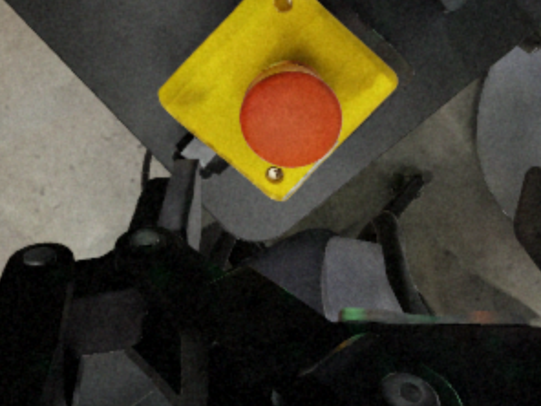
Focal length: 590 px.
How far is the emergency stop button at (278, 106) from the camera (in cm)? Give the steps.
True span ≈ 4.1 cm
Opposite edges: (252, 80), (326, 155)
Apparent span = √((326 - 252)² + (155 - 80)²) = 105 px
Distance = focal length × true span / apparent span = 590 × 4.1 / 105 = 23.0 cm
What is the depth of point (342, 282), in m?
0.67
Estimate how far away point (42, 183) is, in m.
1.16
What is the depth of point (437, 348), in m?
0.09
